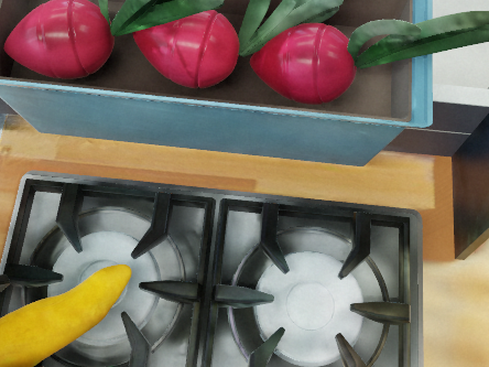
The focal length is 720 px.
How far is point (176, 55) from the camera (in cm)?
40.7
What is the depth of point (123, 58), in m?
0.45
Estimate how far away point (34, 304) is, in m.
0.44
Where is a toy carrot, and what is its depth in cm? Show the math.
Position in the image: (6, 354)
Edges: (37, 301), (61, 348)
Span in the image = √((61 − 37)² + (348 − 301)²) = 53 px
Physical span ≈ 3.3 cm
Depth = focal length × physical span ÷ span in the image = 720 × 3.3 ÷ 53 = 44.8 cm
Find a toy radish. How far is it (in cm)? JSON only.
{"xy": [300, 53], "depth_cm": 40.5}
